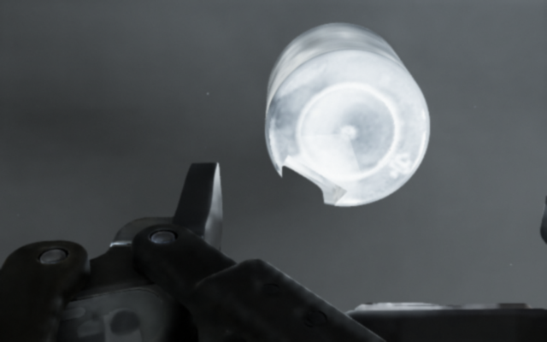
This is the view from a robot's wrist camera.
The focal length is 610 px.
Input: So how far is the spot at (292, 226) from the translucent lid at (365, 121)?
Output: 8.8 cm
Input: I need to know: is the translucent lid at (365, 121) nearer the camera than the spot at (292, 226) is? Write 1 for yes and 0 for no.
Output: 1
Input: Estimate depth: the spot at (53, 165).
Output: 27.4 cm
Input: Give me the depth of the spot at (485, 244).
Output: 28.7 cm
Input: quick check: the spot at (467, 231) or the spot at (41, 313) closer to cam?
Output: The spot at (41, 313)
